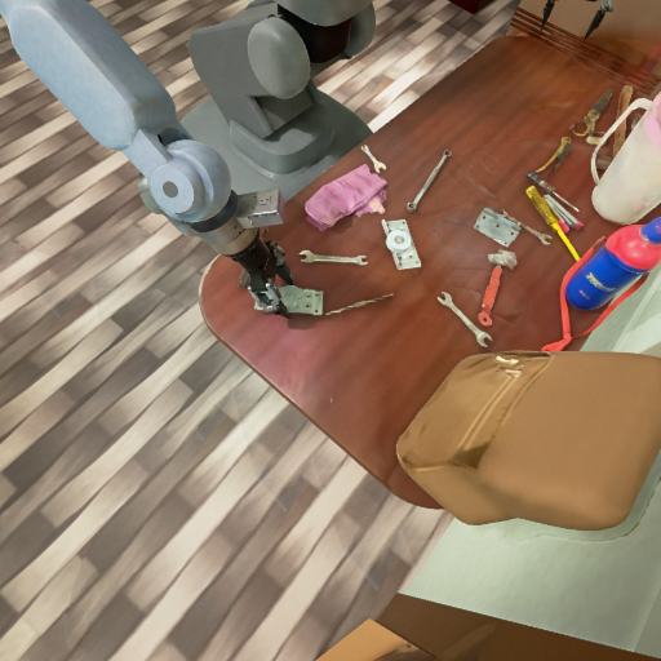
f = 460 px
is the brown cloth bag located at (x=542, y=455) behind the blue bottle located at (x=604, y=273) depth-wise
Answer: No
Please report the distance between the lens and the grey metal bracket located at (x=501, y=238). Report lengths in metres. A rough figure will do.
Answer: 0.94
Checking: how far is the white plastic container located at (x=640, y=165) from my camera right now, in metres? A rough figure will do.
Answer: 0.87
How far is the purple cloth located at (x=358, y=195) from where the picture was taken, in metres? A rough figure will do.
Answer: 0.94
